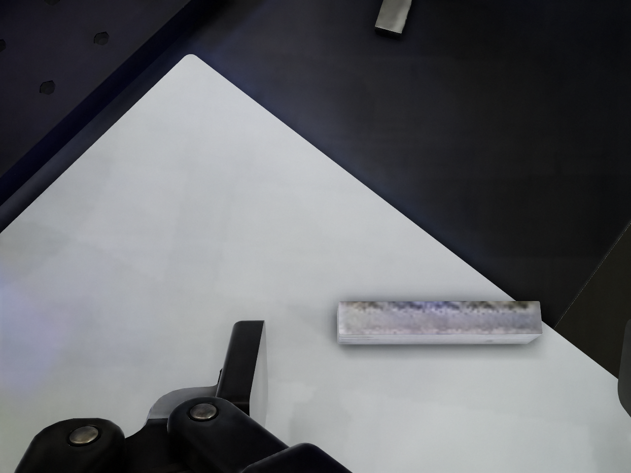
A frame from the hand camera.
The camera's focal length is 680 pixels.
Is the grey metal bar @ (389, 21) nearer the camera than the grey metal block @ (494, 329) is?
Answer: nope
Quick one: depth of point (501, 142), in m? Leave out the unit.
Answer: 0.236
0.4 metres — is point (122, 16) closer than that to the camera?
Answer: yep
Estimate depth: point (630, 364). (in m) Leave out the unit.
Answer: 0.154
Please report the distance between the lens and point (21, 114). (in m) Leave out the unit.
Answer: 0.228
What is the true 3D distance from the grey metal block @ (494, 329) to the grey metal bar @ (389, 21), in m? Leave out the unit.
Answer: 0.120
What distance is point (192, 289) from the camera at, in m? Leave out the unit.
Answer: 0.215
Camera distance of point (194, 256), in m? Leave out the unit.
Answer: 0.219
